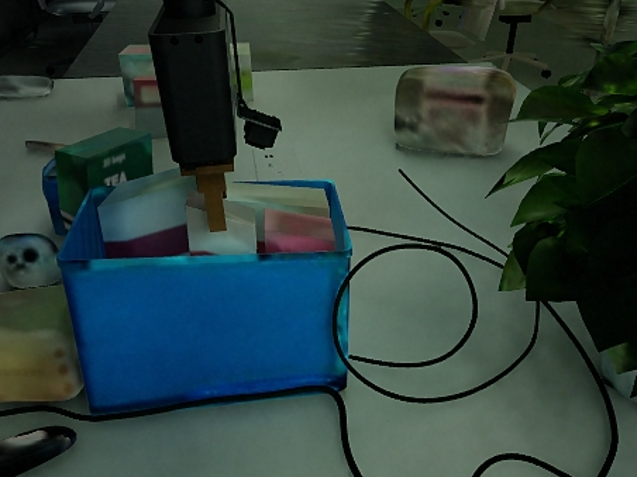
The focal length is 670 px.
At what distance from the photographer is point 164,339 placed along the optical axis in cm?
57.3

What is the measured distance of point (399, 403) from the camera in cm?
61.1

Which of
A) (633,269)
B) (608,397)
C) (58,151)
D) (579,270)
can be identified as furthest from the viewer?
(58,151)

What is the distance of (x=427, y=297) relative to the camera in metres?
0.765

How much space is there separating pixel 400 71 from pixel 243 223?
4.070ft

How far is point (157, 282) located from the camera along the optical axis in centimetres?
54.8

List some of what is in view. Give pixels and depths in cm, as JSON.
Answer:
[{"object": "green plant", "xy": [617, 231], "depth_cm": 45.0}]

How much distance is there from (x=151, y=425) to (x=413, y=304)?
1.023 ft

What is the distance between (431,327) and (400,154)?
519 millimetres

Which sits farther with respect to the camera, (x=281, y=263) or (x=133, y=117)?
(x=133, y=117)

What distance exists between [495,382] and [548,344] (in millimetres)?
93

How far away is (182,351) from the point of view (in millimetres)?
580

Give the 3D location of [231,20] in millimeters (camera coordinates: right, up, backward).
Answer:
(-64, 163, -504)

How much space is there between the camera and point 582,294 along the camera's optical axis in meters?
0.477

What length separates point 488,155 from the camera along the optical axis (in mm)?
1159

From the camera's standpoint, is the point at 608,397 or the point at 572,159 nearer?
the point at 572,159

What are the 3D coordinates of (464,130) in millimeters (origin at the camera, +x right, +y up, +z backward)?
(249, 185, -1128)

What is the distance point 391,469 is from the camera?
542mm
